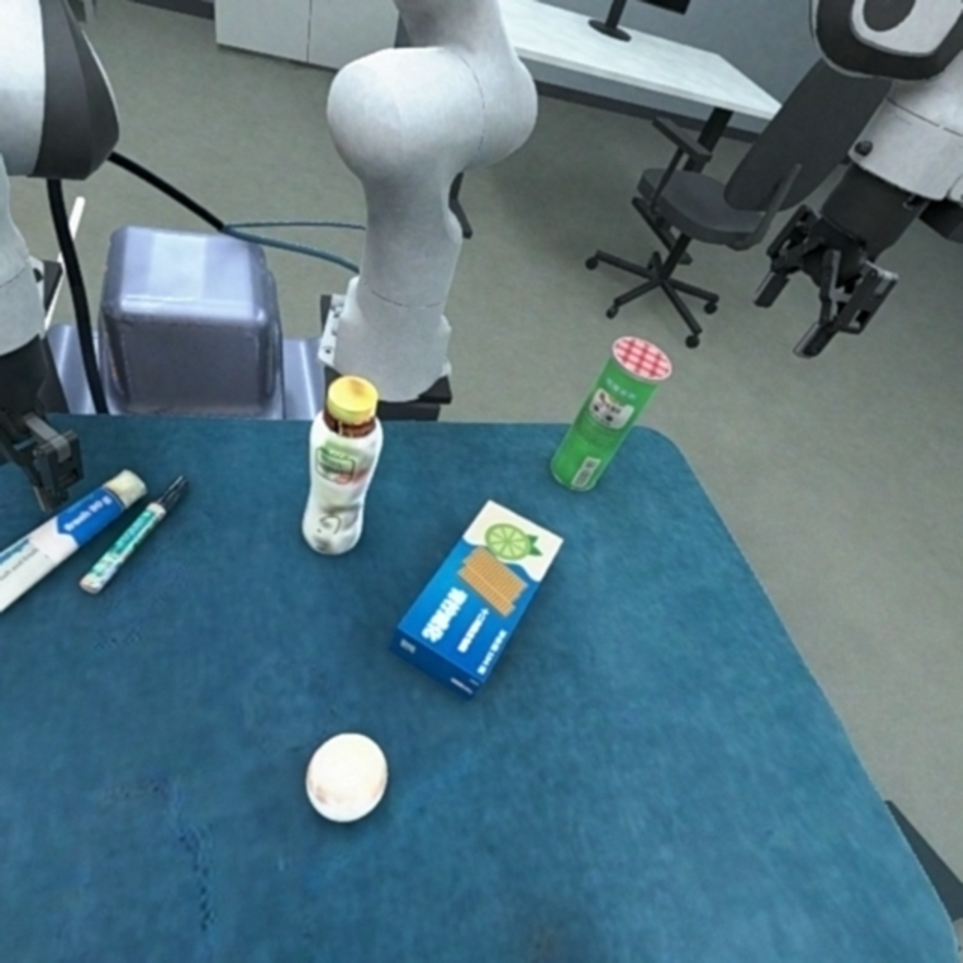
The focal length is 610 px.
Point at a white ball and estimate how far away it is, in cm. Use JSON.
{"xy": [349, 795], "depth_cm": 46.2}
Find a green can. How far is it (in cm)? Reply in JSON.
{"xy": [572, 465], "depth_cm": 78.9}
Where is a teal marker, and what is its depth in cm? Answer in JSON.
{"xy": [131, 542], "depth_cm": 58.4}
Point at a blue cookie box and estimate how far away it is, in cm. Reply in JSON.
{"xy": [447, 625], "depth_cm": 58.3}
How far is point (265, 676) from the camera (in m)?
0.56
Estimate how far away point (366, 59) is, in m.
0.53
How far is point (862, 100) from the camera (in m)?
1.94
